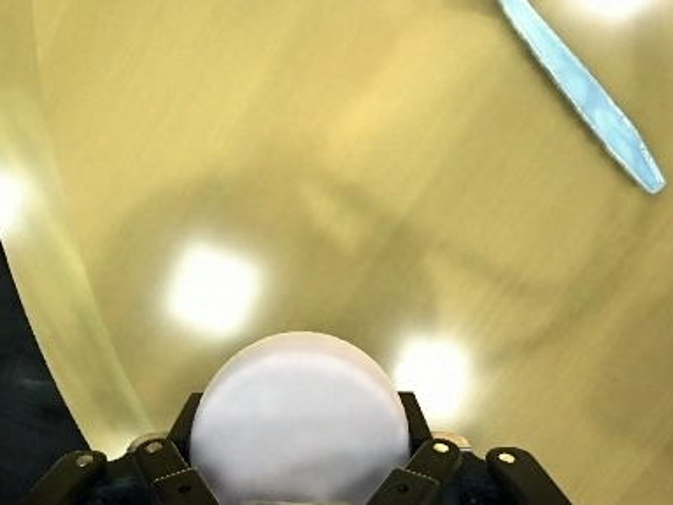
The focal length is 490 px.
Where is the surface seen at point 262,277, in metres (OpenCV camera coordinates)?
(-0.031, 0.010, 0.201)

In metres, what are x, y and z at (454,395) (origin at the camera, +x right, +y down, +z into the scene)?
(0.051, 0.061, 0.213)

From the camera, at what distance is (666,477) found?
8.76 inches

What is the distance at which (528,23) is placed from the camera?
182 mm

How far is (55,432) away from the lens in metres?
0.808

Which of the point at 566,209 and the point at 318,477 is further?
the point at 566,209

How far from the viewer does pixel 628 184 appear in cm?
19.8

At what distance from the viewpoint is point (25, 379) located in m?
0.789

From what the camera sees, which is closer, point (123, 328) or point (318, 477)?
point (318, 477)

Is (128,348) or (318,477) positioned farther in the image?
(128,348)

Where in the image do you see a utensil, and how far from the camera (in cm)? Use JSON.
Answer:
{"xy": [617, 144], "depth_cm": 19.2}

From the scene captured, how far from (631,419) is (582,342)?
4.3 centimetres

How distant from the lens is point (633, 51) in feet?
0.620

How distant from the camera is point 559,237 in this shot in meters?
0.201

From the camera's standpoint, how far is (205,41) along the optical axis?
0.184 m

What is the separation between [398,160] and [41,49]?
0.143 meters

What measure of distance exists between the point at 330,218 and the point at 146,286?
0.081 meters

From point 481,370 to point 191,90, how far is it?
0.164 metres
